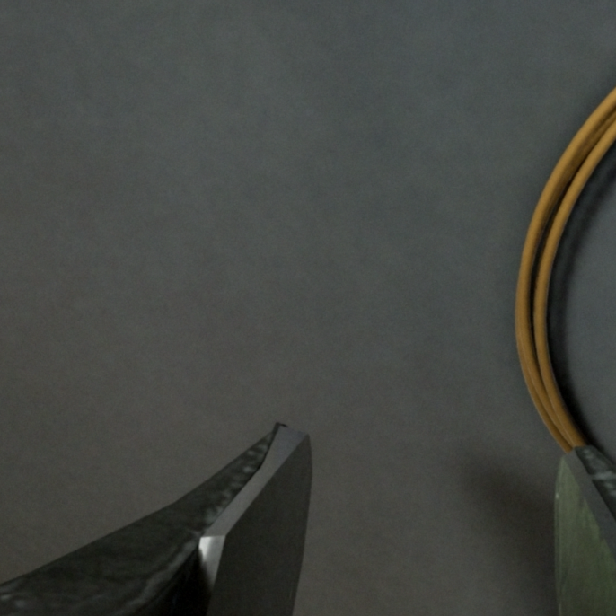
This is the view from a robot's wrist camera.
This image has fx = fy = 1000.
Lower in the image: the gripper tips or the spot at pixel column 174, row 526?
The spot at pixel column 174, row 526.
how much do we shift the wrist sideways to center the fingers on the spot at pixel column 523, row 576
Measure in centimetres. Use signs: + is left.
-2.1
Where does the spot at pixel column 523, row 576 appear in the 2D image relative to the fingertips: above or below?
Below.
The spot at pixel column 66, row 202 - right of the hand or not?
No.
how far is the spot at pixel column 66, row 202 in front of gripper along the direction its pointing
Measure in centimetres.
4.8
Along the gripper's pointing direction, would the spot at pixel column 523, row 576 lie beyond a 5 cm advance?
No.
